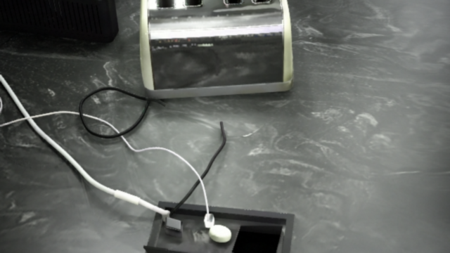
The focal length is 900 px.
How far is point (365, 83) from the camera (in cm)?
169.5
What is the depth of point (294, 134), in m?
1.598
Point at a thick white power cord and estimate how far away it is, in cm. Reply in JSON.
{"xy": [121, 195], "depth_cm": 145.0}
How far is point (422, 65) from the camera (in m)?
1.732
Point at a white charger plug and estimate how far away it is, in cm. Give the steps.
Location: (223, 235)
Edges: (209, 231), (231, 236)
Size in the image = √((231 − 209)² + (236 − 231)²) = 23 px
Actual size ≈ 3.5 cm
Depth = focal length × actual size ÷ size in the image = 900 × 3.5 ÷ 23 = 137.0 cm
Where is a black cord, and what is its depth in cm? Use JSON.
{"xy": [91, 93], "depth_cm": 165.2}
